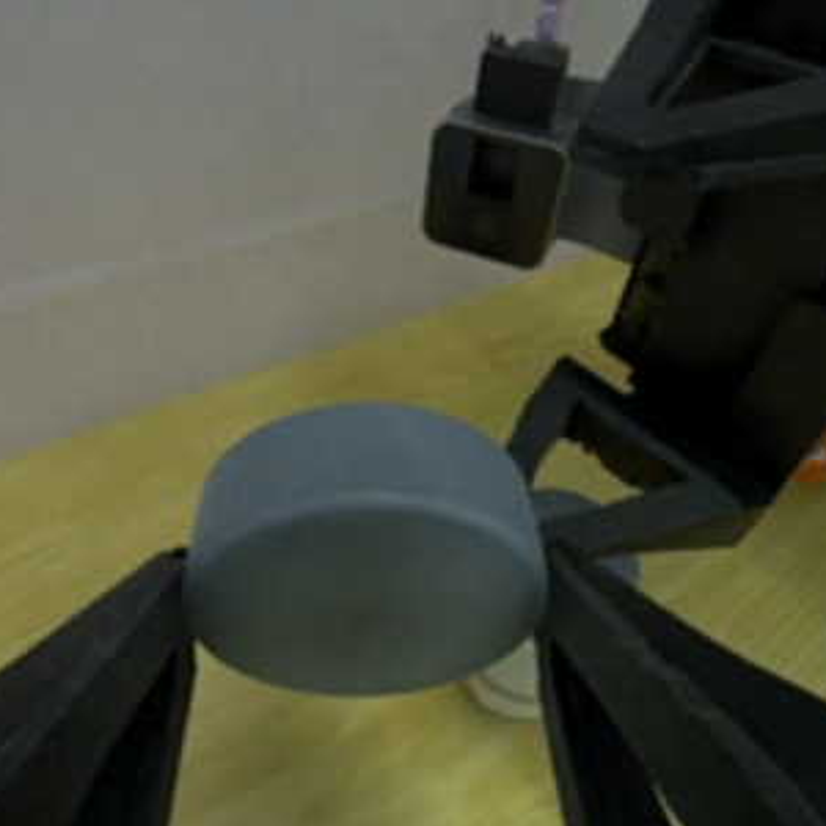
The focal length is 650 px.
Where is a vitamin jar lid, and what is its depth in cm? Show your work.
Location: (397, 557)
Edge pixels: (187, 549), (542, 549)
Size in the image = 542 − 187 = 355 px
Real size ≈ 4.4 cm
Distance = focal length × real size ÷ size in the image = 650 × 4.4 ÷ 355 = 8.1 cm
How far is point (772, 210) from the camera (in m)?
0.147
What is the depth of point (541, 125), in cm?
18.1
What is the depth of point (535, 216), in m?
0.190
